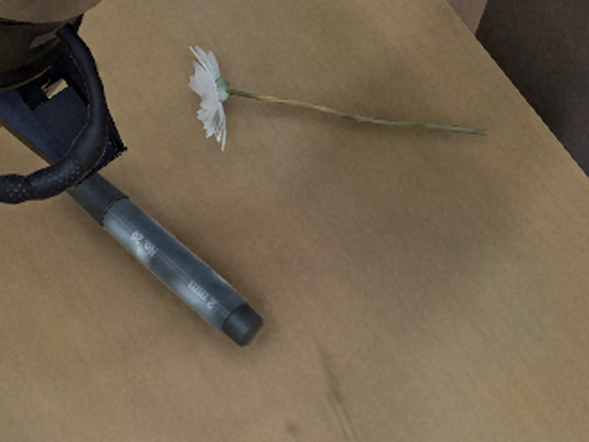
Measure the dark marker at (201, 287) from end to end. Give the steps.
Real span ≈ 10.1 cm
Edges: (109, 207), (257, 337)
Span in the image = √((257 − 109)² + (337 − 207)²) = 197 px
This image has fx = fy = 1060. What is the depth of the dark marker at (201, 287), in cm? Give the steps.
Distance = focal length × real span ÷ span in the image = 1060 × 10.1 ÷ 197 = 54.3 cm
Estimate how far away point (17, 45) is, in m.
0.305
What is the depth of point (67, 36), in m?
0.309
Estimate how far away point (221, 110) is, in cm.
58.3
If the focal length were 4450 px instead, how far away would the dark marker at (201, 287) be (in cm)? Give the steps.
Distance = focal length × real span ÷ span in the image = 4450 × 10.1 ÷ 197 = 228.1 cm
